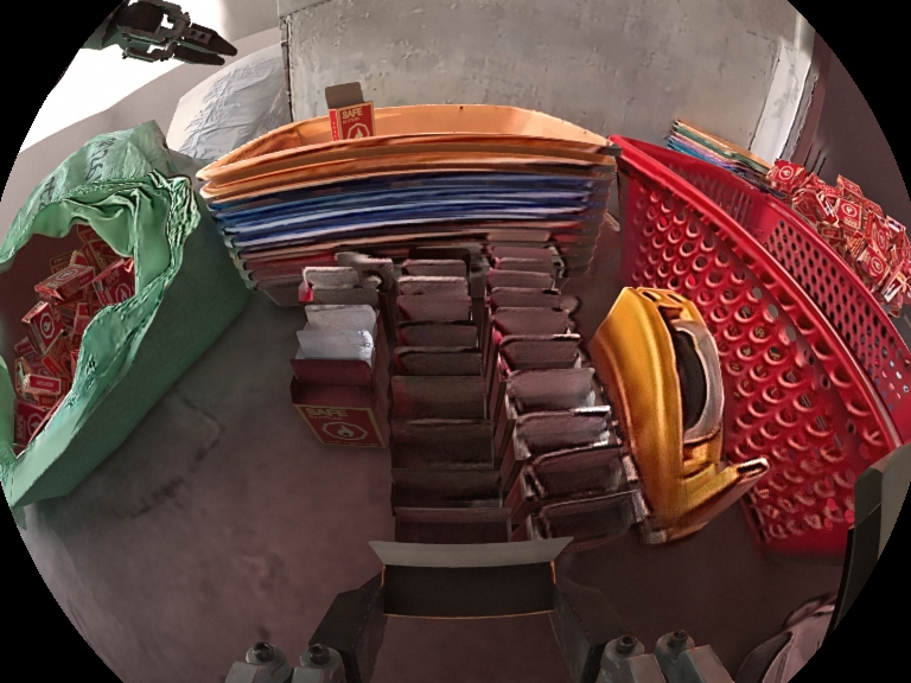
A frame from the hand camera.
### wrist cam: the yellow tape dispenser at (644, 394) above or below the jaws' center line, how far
Up 6.7 cm.

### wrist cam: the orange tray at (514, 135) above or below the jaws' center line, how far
Up 26.5 cm.

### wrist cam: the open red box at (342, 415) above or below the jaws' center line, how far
Up 5.4 cm.

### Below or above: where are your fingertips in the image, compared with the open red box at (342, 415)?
Below.

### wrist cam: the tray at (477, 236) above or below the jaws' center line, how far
Up 21.5 cm.

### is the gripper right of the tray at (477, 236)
No.

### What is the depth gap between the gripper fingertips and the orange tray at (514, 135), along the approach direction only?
~7.3 cm.

